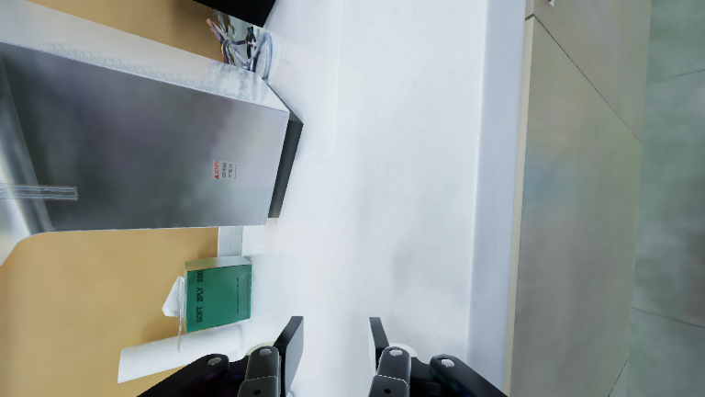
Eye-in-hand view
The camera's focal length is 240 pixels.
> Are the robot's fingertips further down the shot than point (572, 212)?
yes
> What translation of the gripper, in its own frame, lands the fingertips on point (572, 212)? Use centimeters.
25.1 to the right, 7.4 up, 11.5 forward
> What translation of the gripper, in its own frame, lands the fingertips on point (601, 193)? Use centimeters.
35.8 to the right, 10.1 up, 18.7 forward
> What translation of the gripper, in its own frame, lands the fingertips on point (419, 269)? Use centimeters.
5.3 to the right, 3.7 up, 0.6 forward
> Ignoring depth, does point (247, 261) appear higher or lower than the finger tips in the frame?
higher
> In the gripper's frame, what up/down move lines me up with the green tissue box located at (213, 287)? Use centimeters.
7.1 down
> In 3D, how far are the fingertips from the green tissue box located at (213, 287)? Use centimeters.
43.4
